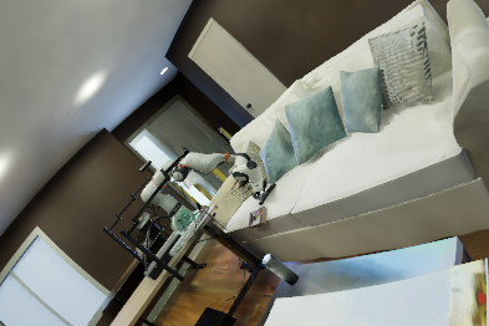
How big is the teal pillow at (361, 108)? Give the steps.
True span: about 32.4 cm
Opposite edges: (359, 70), (363, 133)
Apparent span = sqrt((363 - 359)^2 + (133 - 70)^2) = 63 px
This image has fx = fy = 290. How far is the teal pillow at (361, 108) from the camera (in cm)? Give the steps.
Distance from the camera = focal length * true span / apparent span = 290 * 32.4 / 63 = 149.1 cm
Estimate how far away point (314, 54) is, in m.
3.089
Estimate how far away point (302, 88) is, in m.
1.968
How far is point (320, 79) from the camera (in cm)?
177.8
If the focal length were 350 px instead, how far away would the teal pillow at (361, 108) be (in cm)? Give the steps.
Distance from the camera = focal length * true span / apparent span = 350 * 32.4 / 63 = 180.0 cm
